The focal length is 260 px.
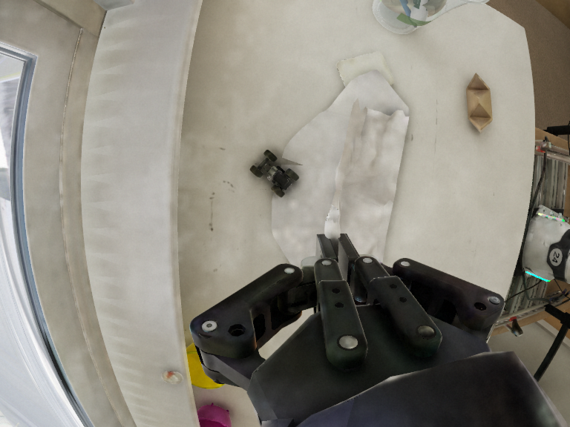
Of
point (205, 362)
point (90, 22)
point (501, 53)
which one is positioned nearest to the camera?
point (205, 362)

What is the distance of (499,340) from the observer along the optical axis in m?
1.12

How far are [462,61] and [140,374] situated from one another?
47.4 cm

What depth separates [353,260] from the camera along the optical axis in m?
0.13

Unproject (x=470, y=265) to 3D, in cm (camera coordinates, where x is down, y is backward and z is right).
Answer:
(6.3, -26.0, 22.4)

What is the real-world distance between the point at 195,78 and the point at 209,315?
0.717 feet

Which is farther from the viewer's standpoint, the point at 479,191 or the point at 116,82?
the point at 479,191

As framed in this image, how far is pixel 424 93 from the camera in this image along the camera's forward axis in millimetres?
224

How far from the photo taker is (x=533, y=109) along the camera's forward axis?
0.23 meters

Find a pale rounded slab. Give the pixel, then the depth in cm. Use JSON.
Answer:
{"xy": [354, 70], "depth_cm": 21.7}

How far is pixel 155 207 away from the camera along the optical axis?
165 mm

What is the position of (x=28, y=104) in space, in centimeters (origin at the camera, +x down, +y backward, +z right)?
(-6.7, -9.6, -15.7)

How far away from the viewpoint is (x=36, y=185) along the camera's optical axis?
0.12 m

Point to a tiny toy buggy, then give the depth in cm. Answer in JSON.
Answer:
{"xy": [281, 179], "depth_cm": 22.4}

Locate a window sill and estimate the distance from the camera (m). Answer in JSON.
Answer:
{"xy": [116, 151], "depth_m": 0.157}

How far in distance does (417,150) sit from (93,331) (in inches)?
13.83

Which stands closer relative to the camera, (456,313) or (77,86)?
(456,313)

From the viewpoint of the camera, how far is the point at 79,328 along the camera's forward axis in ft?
0.52

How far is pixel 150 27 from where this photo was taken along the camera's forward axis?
14.1cm

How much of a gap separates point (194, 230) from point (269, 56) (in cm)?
18.1
